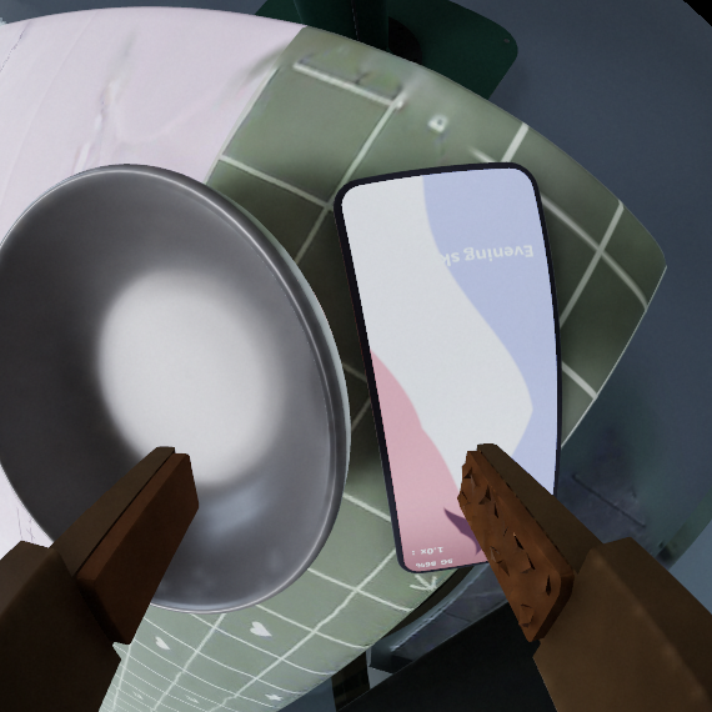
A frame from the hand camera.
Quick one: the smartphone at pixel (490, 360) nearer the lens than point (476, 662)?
yes

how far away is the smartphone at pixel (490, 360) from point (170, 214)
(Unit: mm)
about 107 millimeters

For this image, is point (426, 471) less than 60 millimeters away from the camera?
no

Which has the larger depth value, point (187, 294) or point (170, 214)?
point (187, 294)

